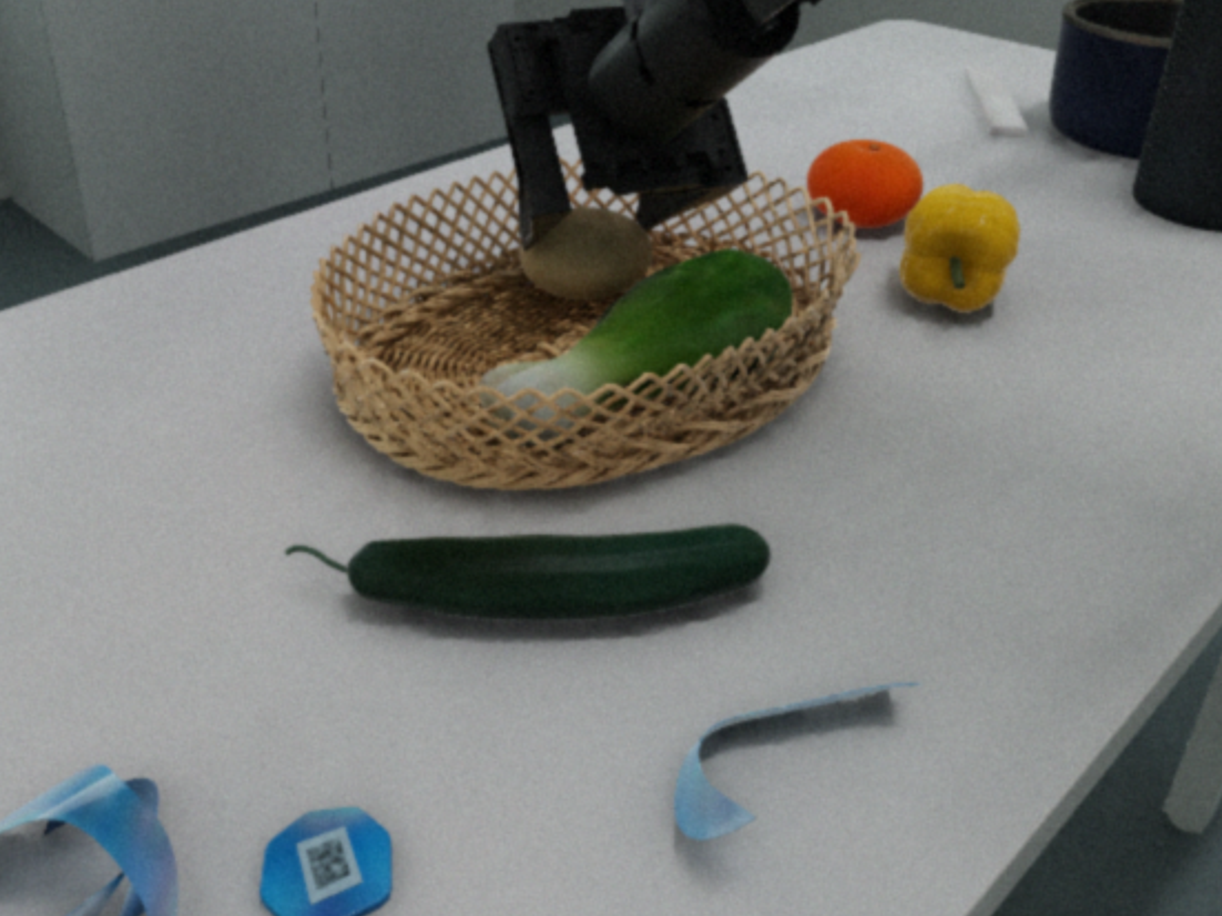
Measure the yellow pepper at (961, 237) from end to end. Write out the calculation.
Real size ≈ 7.2 cm
Endpoints: (944, 304), (973, 191)
Size in pixels = sqrt((973 - 944)^2 + (304 - 191)^2) = 117 px
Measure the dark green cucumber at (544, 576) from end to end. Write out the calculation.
Real size ≈ 16.3 cm
Endpoints: (353, 585), (766, 567)
Size in pixels = sqrt((766 - 353)^2 + (585 - 567)^2) = 413 px
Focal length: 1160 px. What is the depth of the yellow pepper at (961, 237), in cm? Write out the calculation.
Depth = focal length * real size / size in pixels = 1160 * 7.2 / 117 = 71.4 cm
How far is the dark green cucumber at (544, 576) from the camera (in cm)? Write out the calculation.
Depth = focal length * real size / size in pixels = 1160 * 16.3 / 413 = 45.8 cm
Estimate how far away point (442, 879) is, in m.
0.360
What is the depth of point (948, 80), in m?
1.092
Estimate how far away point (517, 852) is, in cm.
36.8
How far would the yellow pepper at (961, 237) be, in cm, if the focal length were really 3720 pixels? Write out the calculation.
Depth = focal length * real size / size in pixels = 3720 * 7.2 / 117 = 228.9 cm
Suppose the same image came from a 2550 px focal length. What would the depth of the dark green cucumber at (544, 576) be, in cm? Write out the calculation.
Depth = focal length * real size / size in pixels = 2550 * 16.3 / 413 = 100.6 cm
